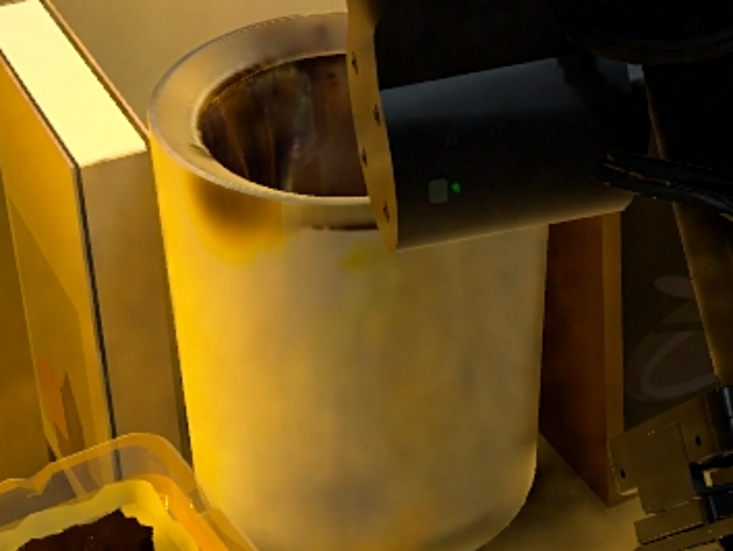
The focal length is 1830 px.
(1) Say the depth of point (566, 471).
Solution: Approximately 682 mm
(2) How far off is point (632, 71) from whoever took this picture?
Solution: Approximately 428 mm
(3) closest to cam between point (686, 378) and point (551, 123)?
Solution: Point (551, 123)
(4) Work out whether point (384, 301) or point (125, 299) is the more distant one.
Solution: Point (125, 299)
